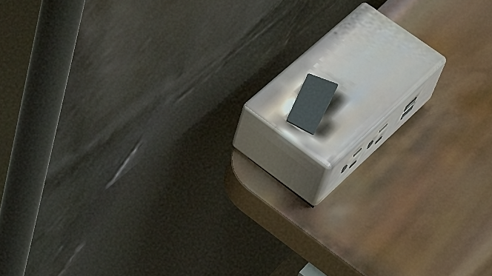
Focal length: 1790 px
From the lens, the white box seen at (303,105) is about 116 centimetres away.
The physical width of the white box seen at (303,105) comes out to 8 centimetres.
